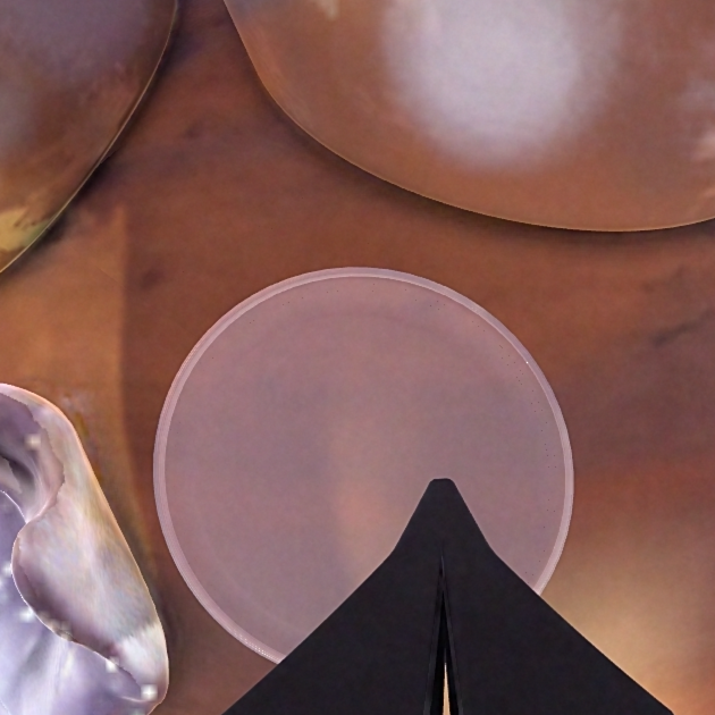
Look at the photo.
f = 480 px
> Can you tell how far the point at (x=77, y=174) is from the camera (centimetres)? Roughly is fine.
approximately 19 cm
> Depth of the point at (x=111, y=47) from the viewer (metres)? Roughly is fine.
approximately 0.16 m
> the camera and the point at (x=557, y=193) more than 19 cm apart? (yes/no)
no
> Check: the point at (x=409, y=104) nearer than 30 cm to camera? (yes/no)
yes
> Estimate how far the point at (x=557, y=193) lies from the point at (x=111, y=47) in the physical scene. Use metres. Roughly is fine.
approximately 0.20 m
